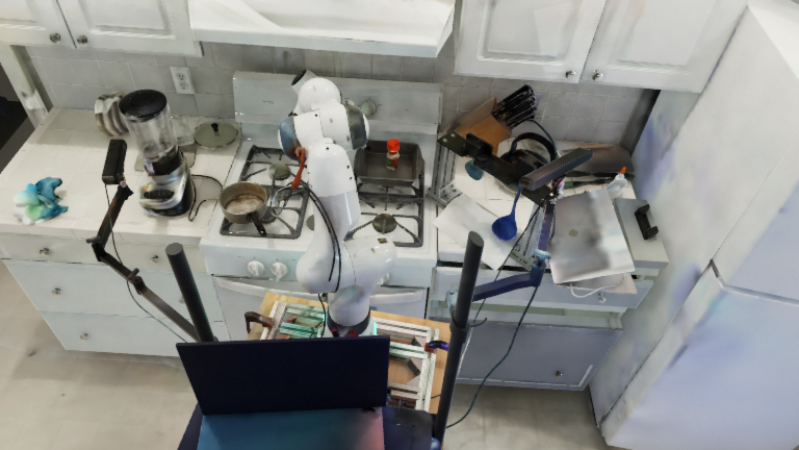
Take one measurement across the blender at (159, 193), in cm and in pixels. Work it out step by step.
Actual size ≈ 17.8 cm
Opposite edges: (138, 201), (192, 182)
Size in the image = sqrt((192 - 138)^2 + (201 - 182)^2) = 57 px
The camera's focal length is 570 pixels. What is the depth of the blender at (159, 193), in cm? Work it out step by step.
Distance = focal length * actual size / size in the image = 570 * 17.8 / 57 = 178.0 cm
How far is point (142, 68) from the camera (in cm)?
210.6
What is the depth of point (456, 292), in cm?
115.6
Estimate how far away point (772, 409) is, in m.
2.00
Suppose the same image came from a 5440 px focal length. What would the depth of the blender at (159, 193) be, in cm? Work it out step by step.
Distance = focal length * actual size / size in the image = 5440 * 17.8 / 57 = 1698.8 cm
